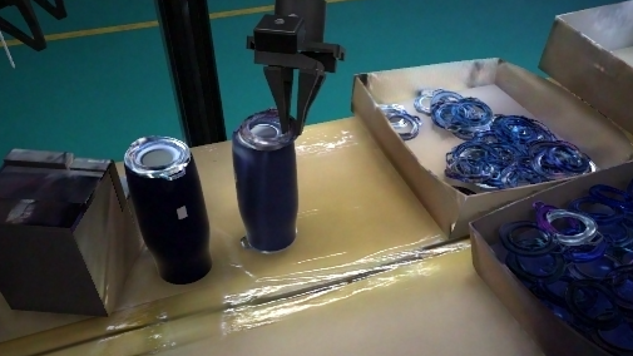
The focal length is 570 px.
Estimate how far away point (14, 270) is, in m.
0.639
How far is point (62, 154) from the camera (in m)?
0.666
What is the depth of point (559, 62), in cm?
112.3
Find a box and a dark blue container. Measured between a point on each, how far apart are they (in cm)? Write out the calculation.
Box: at (87, 253), depth ≈ 62.3 cm
Dark blue container: at (166, 219), depth ≈ 64.5 cm
Difference in the image plane ≈ 8.9 cm
Depth difference = 64.5 − 62.3 = 2.2 cm
Straight-line distance = √(difference in the image plane² + depth difference²) = √(8.9² + 2.2²) = 9.2 cm
